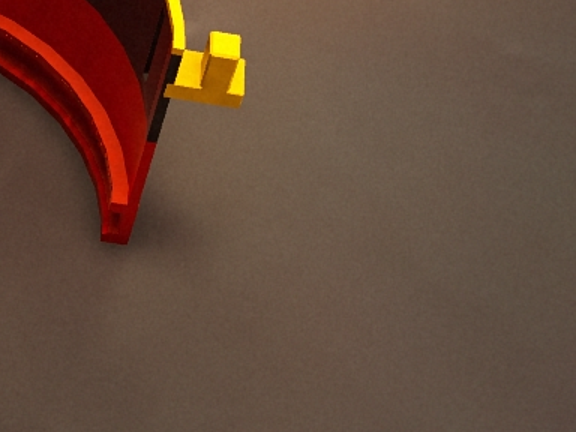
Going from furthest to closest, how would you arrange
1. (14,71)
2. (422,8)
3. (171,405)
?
(422,8), (14,71), (171,405)

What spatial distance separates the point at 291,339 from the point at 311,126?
0.262ft

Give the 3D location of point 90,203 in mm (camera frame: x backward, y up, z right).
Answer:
(-853, 4, -56)

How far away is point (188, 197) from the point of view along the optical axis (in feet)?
2.829

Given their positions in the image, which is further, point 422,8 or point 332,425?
point 422,8

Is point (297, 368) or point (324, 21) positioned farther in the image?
point (324, 21)

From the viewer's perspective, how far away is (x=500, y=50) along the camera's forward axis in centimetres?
92.6

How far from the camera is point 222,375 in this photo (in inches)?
32.51

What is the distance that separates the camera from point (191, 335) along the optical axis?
0.832 meters

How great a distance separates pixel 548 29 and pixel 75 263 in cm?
18.6

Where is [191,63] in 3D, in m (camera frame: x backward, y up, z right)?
(-0.797, 0.041, -0.026)

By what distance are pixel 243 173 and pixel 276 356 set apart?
0.214 ft

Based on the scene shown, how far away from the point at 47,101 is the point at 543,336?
0.522 feet

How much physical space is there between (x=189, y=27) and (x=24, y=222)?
9.5 cm

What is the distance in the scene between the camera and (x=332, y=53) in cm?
91.0

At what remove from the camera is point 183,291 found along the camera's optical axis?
2.758 feet

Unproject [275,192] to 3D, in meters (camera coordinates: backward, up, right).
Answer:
(-0.871, 0.007, -0.004)

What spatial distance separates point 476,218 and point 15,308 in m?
0.145

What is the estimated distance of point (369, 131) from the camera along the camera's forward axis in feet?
2.932

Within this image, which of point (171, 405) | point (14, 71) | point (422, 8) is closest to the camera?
point (171, 405)

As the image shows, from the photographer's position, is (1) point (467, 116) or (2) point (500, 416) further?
(1) point (467, 116)

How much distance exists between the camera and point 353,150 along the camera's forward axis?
2.911ft

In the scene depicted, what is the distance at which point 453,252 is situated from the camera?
0.872 metres
